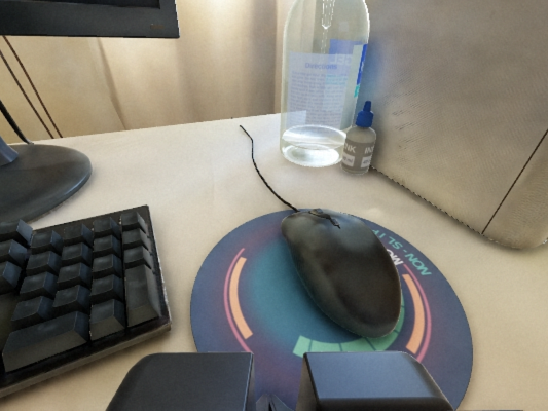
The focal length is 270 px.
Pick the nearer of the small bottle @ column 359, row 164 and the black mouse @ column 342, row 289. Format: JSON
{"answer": "black mouse"}

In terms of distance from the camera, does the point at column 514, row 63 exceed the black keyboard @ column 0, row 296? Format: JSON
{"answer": true}

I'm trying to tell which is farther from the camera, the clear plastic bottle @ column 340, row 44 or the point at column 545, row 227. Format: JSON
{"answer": "clear plastic bottle @ column 340, row 44"}

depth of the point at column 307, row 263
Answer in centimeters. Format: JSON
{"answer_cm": 18.1}

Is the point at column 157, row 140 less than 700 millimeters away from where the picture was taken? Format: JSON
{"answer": true}

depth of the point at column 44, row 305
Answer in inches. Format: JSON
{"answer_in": 6.2}

